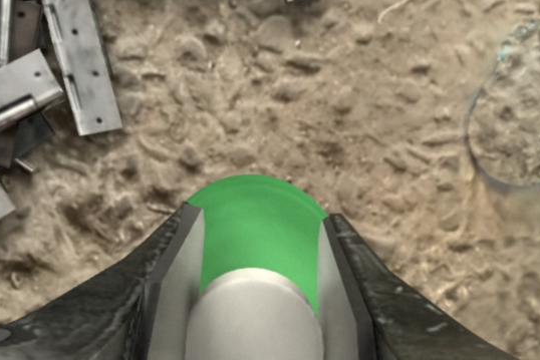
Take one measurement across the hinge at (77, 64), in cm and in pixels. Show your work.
Physical size ≈ 3.3 cm
Edges: (61, 69), (104, 57)
Apparent size = sqrt((104 - 61)^2 + (69 - 57)^2) = 45 px
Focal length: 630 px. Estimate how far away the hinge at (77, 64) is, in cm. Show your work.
Distance from the camera = focal length * physical size / apparent size = 630 * 3.3 / 45 = 46.2 cm
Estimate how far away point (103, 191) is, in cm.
47.4
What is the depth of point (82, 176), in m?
0.475
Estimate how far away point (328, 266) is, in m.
0.122
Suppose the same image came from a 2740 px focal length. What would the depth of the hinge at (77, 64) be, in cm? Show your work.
Distance from the camera = focal length * physical size / apparent size = 2740 * 3.3 / 45 = 200.9 cm
